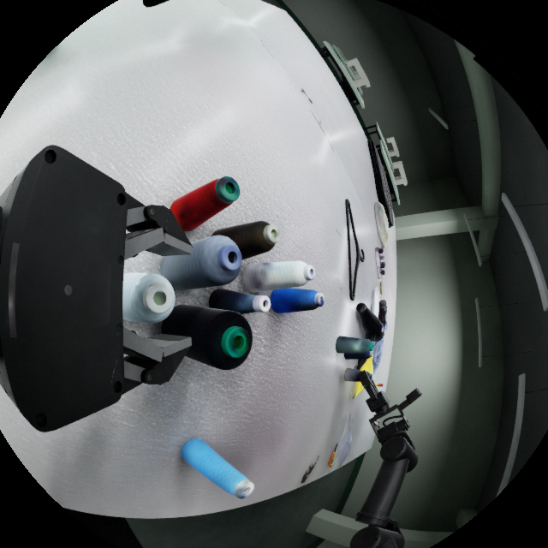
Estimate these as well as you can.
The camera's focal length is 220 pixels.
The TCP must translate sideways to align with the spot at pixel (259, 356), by 22mm right.
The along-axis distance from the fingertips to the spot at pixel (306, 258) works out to 371mm.
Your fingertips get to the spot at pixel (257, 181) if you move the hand 16mm right, 220mm up and 226mm forward.
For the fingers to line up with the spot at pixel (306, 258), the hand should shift 114mm right.
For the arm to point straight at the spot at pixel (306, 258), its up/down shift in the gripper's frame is 92mm up.
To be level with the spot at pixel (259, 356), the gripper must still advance 228mm.
